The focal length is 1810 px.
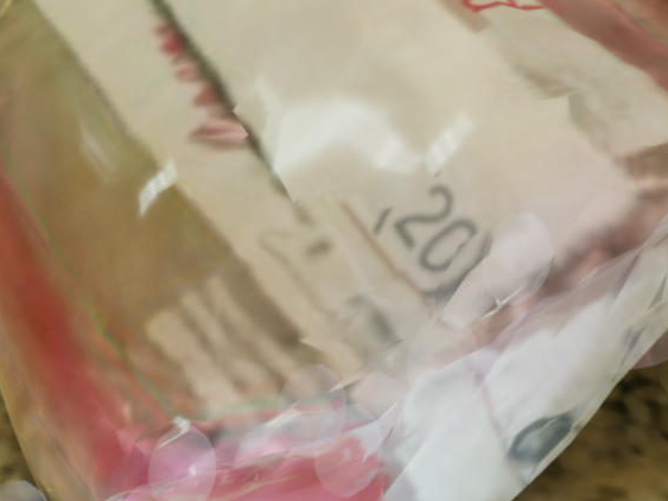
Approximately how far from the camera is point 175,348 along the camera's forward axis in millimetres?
289

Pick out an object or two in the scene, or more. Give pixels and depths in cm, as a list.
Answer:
- clear plastic bag (171, 156): 30.9 cm

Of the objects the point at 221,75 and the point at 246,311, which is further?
the point at 221,75

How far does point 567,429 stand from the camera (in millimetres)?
321

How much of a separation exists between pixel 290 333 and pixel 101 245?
0.039 metres

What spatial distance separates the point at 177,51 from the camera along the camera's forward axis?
33.4cm

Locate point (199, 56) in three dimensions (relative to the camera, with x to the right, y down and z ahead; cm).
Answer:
(-2.4, -3.5, 33.1)

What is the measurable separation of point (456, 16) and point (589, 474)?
0.094 m

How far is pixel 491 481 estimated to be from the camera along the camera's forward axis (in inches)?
12.59

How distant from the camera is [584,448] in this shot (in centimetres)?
35.5

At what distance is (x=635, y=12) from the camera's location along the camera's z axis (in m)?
0.333

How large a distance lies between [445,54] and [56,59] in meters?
0.077

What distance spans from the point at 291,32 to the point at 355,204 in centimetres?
4.6

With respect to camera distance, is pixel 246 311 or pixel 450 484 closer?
pixel 246 311

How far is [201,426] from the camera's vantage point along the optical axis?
0.281 m

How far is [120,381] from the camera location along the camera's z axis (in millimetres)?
291

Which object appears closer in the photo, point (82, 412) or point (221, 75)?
point (82, 412)

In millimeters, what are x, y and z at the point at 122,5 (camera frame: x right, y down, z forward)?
(-41, -47, 348)
